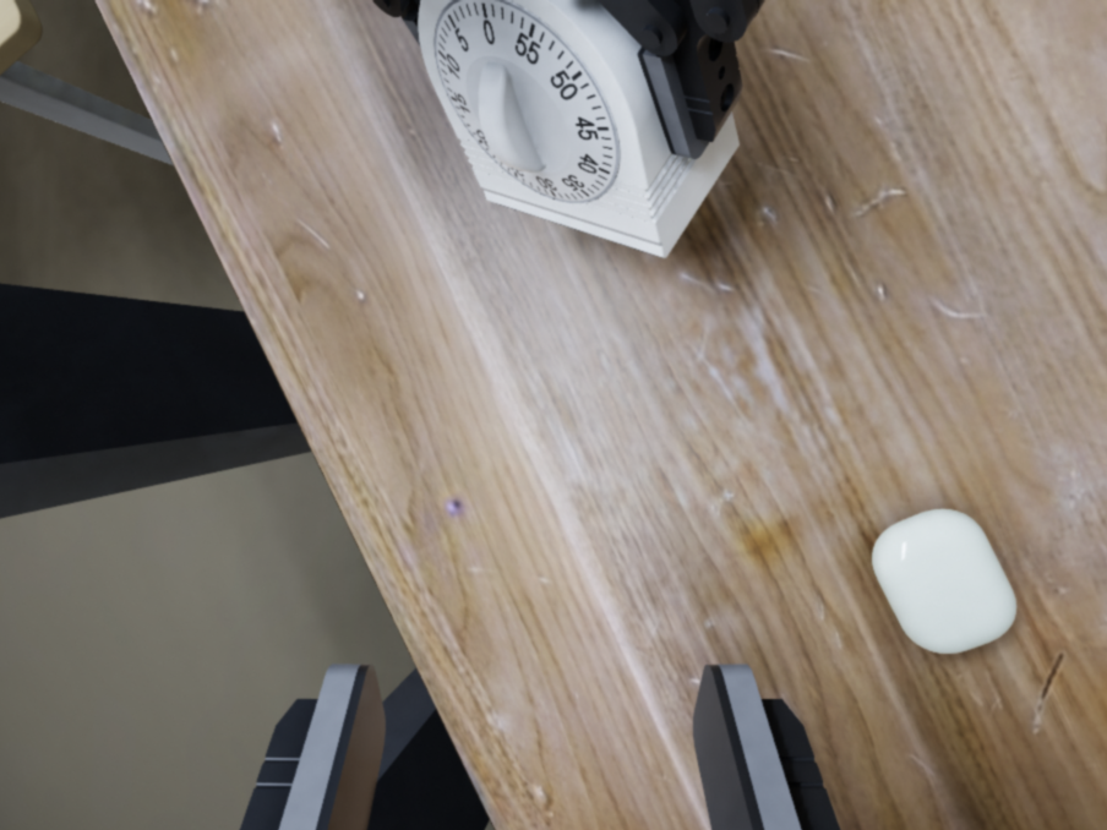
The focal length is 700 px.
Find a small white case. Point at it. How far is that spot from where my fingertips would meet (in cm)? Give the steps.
Where the fingertips would meet: at (539, 706), depth ≈ 12.3 cm
Small white case: at (920, 550), depth ≈ 29.1 cm
Forward = object depth - fingertip depth = 29.1 - 12.3 = 16.8 cm
Right of the fingertips ≈ 15.8 cm
Down from the fingertips ≈ -0.8 cm
Total distance = √(forward² + right² + down²) = √(16.8² + 15.8² + (-0.8)²) = 23.1 cm
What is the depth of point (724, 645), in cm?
33.9
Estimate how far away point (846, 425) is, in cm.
31.2
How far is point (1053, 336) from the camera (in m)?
0.29
